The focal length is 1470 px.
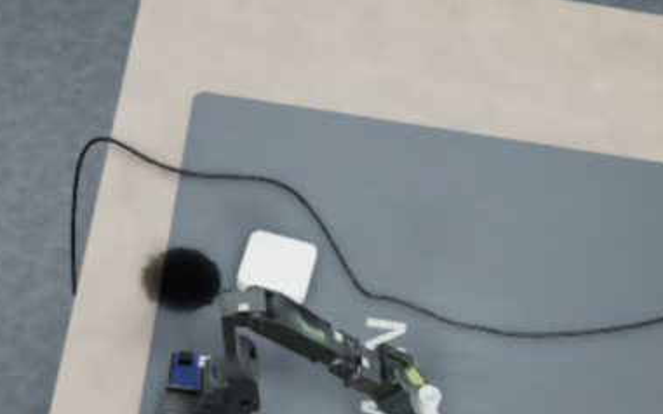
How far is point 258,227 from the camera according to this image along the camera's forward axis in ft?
5.003

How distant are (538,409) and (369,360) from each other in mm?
221

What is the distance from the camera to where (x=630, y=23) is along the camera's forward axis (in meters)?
1.850

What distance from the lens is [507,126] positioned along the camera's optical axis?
1689 millimetres

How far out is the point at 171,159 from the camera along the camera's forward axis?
1.571 metres

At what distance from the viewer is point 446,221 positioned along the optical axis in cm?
157.2

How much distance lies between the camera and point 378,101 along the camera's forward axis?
5.515 feet

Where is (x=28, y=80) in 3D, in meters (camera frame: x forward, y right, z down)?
(2.659, -0.547, -0.228)

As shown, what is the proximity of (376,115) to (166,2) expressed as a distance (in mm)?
291

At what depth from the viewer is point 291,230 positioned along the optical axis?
60.20 inches

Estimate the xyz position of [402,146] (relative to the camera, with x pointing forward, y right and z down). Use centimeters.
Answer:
(163.6, 8.0, -6.7)

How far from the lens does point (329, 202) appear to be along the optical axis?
1563 mm

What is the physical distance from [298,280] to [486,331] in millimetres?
197

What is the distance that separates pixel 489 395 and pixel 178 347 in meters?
0.306

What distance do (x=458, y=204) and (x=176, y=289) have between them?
33.3 centimetres

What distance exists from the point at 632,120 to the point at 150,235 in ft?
1.979

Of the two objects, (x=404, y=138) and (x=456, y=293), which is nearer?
(x=456, y=293)

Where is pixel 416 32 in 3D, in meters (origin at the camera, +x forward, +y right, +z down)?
(1.772, 0.103, -0.212)

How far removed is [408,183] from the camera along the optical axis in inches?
63.00
